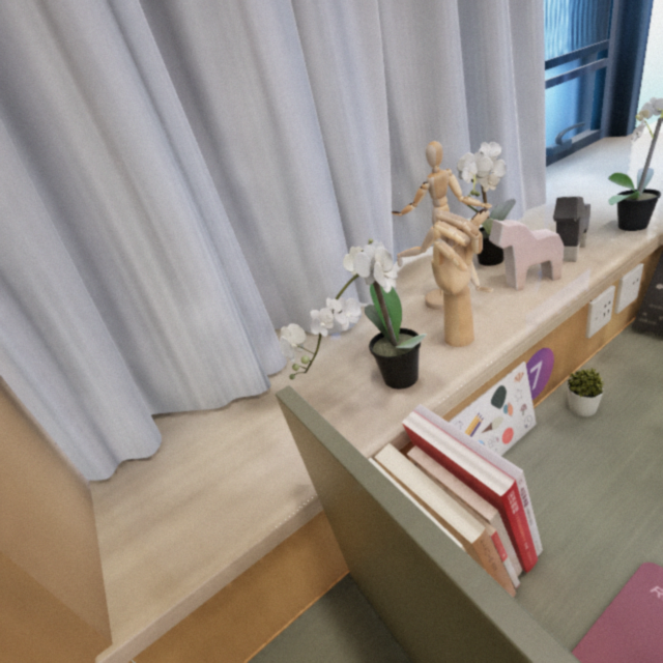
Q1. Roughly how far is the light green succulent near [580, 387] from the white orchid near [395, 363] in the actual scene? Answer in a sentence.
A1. The actual distance between the light green succulent near [580, 387] and the white orchid near [395, 363] is close to 392 mm.

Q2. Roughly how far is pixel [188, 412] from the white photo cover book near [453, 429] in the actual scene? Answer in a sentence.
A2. The actual distance between pixel [188, 412] and the white photo cover book near [453, 429] is close to 483 mm.

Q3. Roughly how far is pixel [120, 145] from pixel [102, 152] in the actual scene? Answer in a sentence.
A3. The actual distance between pixel [120, 145] and pixel [102, 152] is close to 25 mm.

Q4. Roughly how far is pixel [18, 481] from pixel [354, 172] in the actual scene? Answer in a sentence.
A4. The actual distance between pixel [18, 481] and pixel [354, 172] is close to 696 mm.

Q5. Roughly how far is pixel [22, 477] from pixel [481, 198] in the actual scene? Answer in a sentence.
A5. The actual distance between pixel [22, 477] and pixel [481, 198] is close to 1175 mm.

